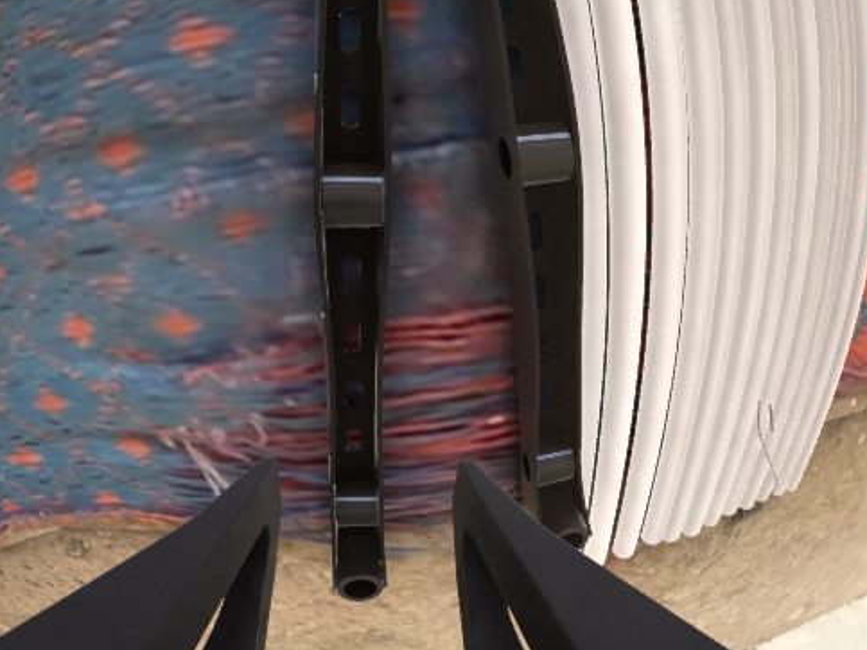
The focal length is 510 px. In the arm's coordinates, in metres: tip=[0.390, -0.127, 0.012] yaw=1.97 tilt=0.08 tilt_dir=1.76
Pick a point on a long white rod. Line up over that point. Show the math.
Long white rod: pixel (625, 155)
Spot straight below the gripper: (353, 330)
Error right in the picture ~ 0.081 m
Error up in the picture ~ 0.067 m
Picture right, in the arm's axes = (cos(yaw), sin(yaw)) = (cos(1.97), sin(1.97)) = (-0.389, 0.921)
Picture up, in the arm's axes = (-sin(yaw), cos(yaw)) = (-0.921, -0.389)
Move = error right * picture right + error up * picture up = 0.081 * (-0.389, 0.921) + 0.067 * (-0.921, -0.389) = (-0.093, 0.049) m
Goal = tip + move = (0.390, -0.127) + (-0.093, 0.049) = (0.297, -0.078) m
Distance to move = sqrt((-0.093)**2 + 0.049**2) = 0.105 m
Lined up before the move (within 0.02 m)? 0.105 >= 0.02, so no
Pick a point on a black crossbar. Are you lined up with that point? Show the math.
Black crossbar: pixel (345, 155)
Spot straight below the gripper: (353, 330)
Error right in the picture ~ -0.002 m
Error up in the picture ~ 0.059 m
Picture right, in the arm's axes = (cos(yaw), sin(yaw)) = (cos(1.97), sin(1.97)) = (-0.389, 0.921)
Picture up, in the arm's axes = (-sin(yaw), cos(yaw)) = (-0.921, -0.389)
Move = error right * picture right + error up * picture up = -0.002 * (-0.389, 0.921) + 0.059 * (-0.921, -0.389) = (-0.054, -0.025) m
Goal = tip + move = (0.390, -0.127) + (-0.054, -0.025) = (0.336, -0.152) m
Distance to move = sqrt((-0.054)**2 + (-0.025)**2) = 0.060 m
Lined up (within 0.02 m)? 0.060 >= 0.02, so no
